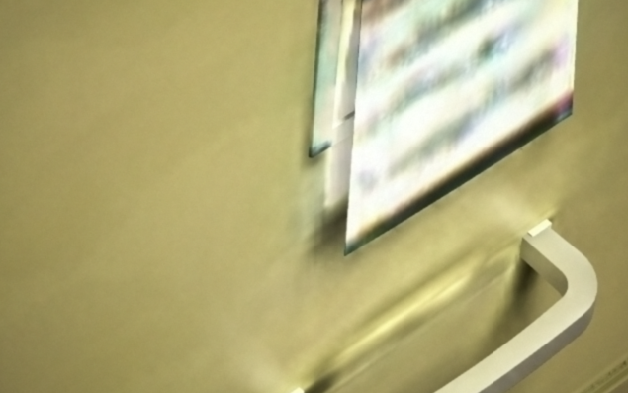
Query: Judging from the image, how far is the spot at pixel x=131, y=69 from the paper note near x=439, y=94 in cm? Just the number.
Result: 10.8
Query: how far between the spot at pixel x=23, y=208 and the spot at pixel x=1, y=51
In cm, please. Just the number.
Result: 4.8
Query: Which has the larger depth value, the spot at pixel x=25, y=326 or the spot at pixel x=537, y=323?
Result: spot at pixel x=537, y=323
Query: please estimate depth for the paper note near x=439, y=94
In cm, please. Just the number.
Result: 70.1
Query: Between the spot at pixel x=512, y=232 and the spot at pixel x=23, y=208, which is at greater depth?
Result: spot at pixel x=512, y=232
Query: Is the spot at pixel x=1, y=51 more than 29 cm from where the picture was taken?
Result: Yep.
